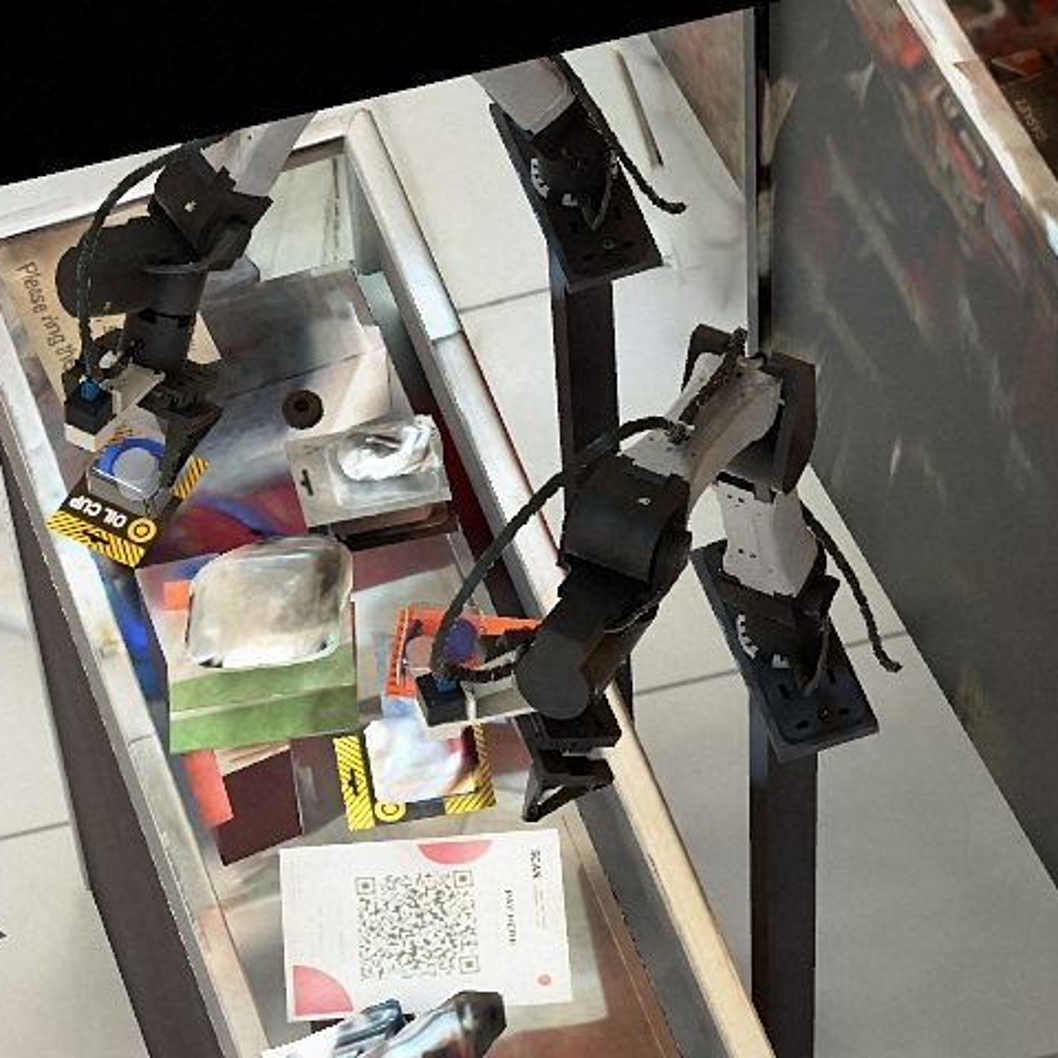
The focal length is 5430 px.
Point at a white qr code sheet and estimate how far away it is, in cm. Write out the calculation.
Position in the image: (441, 942)
Edges: (284, 935), (563, 915)
Apparent size = √((563 - 284)² + (935 - 915)²) = 280 px
True size ≈ 21.9 cm
Distance from the camera = focal length × true size / apparent size = 5430 × 21.9 / 280 = 424.7 cm
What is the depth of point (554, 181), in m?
4.618
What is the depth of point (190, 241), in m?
4.357
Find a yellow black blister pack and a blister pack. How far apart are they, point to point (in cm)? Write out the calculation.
Yellow black blister pack: at (402, 761), depth ≈ 429.0 cm
Blister pack: at (241, 616), depth ≈ 430.9 cm
Difference in the image plane ≈ 17.2 cm
Depth difference = 430.9 - 429.0 = 1.9 cm
Distance = √(difference in the image plane² + depth difference²) = √(17.2² + 1.9²) = 17.3 cm
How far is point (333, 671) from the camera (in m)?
4.326
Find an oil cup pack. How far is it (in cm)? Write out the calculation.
Position in the image: (117, 483)
Edges: (88, 467), (166, 522)
Apparent size = √((166 - 88)² + (522 - 467)²) = 95 px
True size ≈ 7.9 cm
Distance from the camera = focal length × true size / apparent size = 5430 × 7.9 / 95 = 451.5 cm
